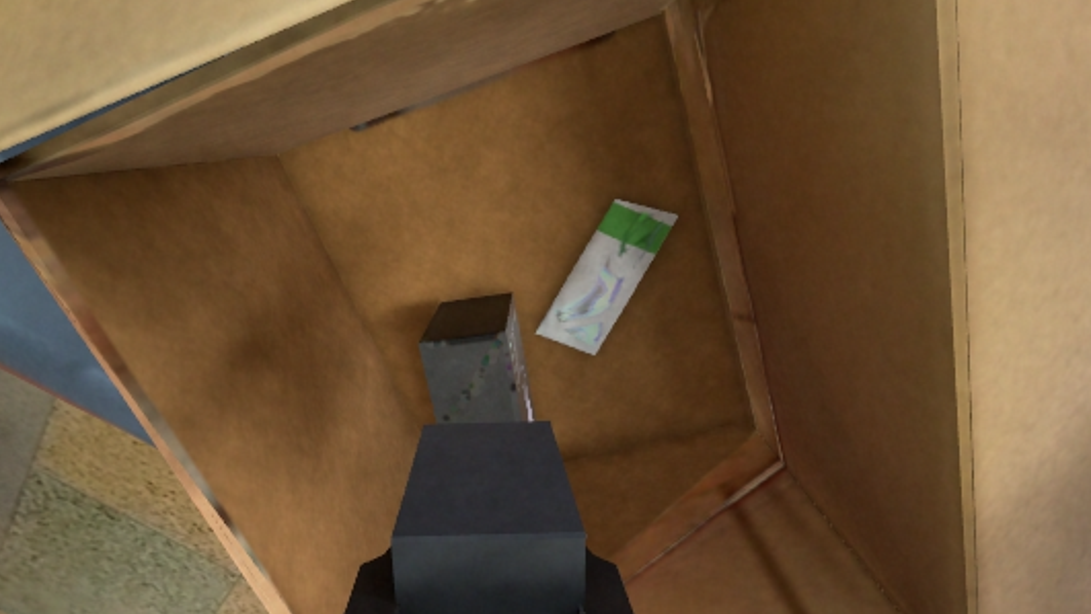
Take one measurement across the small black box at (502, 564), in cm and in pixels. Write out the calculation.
True size ≈ 4.6 cm
Endpoints: (392, 564), (585, 564)
Size in the image = 585 − 392 = 193 px
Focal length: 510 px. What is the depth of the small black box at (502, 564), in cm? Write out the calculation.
Depth = focal length × true size ÷ size in the image = 510 × 4.6 ÷ 193 = 12.2 cm
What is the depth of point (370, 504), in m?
0.406
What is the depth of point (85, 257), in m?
0.233
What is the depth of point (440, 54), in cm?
26.8
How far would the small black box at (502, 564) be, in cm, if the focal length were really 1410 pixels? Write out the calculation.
Depth = focal length × true size ÷ size in the image = 1410 × 4.6 ÷ 193 = 33.6 cm
